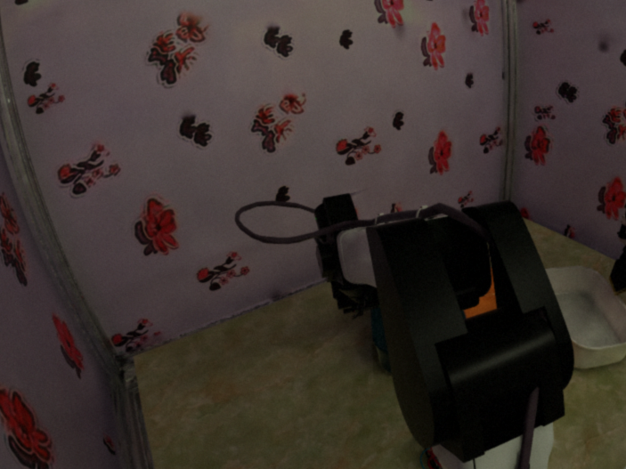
Can you tell how far the spot at pixel (x=126, y=325) is from the camera?
(1) 1.515 m
(2) 0.748 m
(3) 0.369 m
=> 2
Check whether the spot at pixel (x=347, y=300) lies at a greater depth than the spot at pixel (x=560, y=399).
(1) Yes
(2) No
=> 1
Camera-to-spot at pixel (x=52, y=254) range?
(1) 0.367 m
(2) 0.919 m
(3) 0.581 m
=> 3
How far back from the spot at pixel (x=415, y=405) is the spot at pixel (x=248, y=117) along the optical axis?
(1) 0.297 m
(2) 0.540 m
=> 2
From the camera's point of view, is the spot at pixel (x=375, y=379) more than 0.3 m away?
(1) Yes
(2) No
=> 1
